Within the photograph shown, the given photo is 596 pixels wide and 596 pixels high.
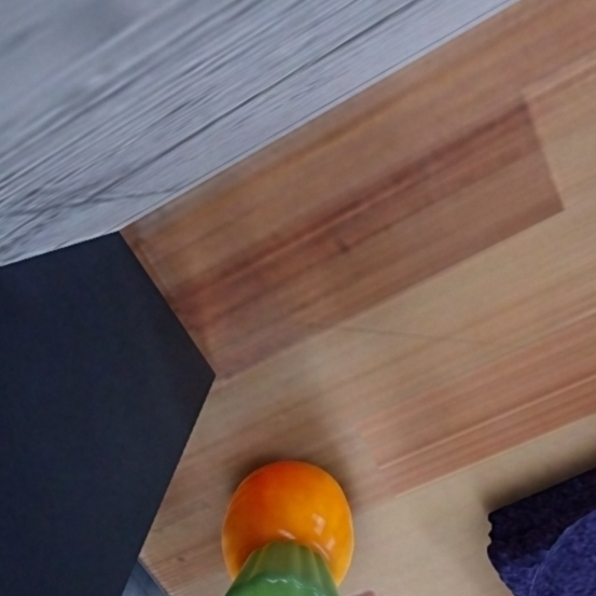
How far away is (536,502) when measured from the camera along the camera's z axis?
0.14 meters

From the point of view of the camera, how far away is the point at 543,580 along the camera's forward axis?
13.6 cm

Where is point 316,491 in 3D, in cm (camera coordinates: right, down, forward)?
(0.5, 5.5, 13.2)

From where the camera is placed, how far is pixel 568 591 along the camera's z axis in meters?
0.14

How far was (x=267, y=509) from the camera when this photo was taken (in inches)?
5.00

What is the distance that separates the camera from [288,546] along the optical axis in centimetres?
11.8

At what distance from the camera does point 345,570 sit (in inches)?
5.10

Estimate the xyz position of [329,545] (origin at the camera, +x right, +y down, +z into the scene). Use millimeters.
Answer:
(8, 67, 124)

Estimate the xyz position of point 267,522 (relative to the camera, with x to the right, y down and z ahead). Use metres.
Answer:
(-0.008, 0.060, 0.125)

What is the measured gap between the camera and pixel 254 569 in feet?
0.36

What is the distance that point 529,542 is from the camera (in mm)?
130

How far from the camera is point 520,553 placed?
12.8cm
